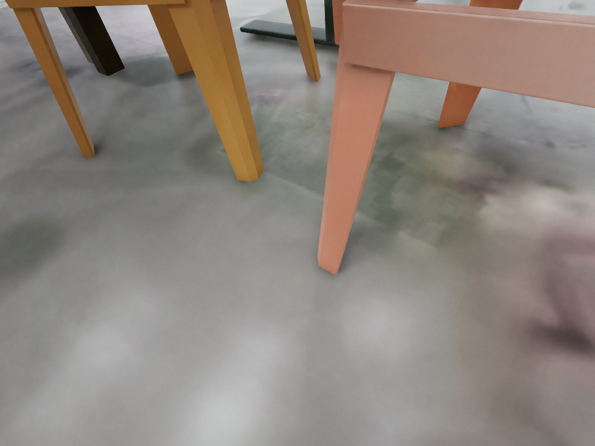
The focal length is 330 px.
Query: In this picture, how far from the camera is point (213,106)? Answer in a sentence.
Result: Along the camera's viewing axis, point (213,106) is 412 mm out.
Query: If I'm looking through this camera, how far away is point (405,71)? Answer in a sentence.
Result: By my estimate, point (405,71) is 181 mm from the camera.
Query: Tell me the depth offset from point (540,60) to point (358,165). Answer in a sentence.
Result: Along the viewing axis, point (358,165) lies beyond point (540,60) by 104 mm.
Query: Which of point (64,87) and point (385,17) is the camera farther from? Answer in a sentence.
Result: Of point (64,87) and point (385,17), the one sitting further away is point (64,87).
Query: What distance is point (180,11) from the camera at? Answer in a sentence.
Result: Along the camera's viewing axis, point (180,11) is 347 mm out.
Query: What's the distance between point (540,60) and point (180,11)? Answer in a sentence.
Result: A string stretched from point (540,60) to point (180,11) would measure 342 mm.
Query: I'd like to know the distance between point (385,17) and point (213,106). Answer in a sentence.
Result: Taking depth into account, point (385,17) and point (213,106) are 289 mm apart.
